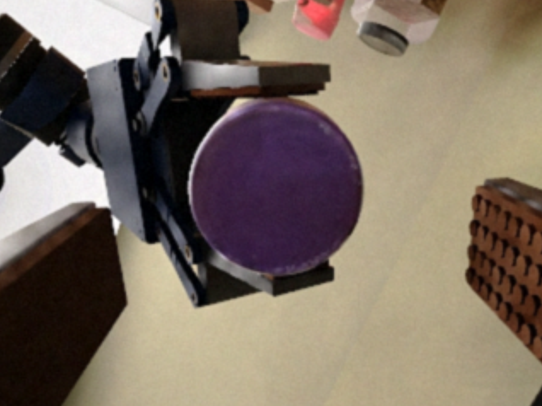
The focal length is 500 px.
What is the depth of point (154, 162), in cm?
22.6
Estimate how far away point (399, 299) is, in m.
0.715
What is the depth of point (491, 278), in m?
0.089
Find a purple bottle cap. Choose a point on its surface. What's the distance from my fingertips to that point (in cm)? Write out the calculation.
Where the fingertips would meet: at (291, 233), depth ≈ 10.5 cm
Purple bottle cap: at (283, 215), depth ≈ 13.5 cm
Ahead = object depth - fingertip depth = 13.5 - 10.5 = 3.0 cm
Right of the fingertips ≈ -0.2 cm
Down from the fingertips ≈ -0.7 cm
Straight-line distance = √(ahead² + right² + down²) = √(3.0² + (-0.2)² + (-0.7)²) = 3.1 cm
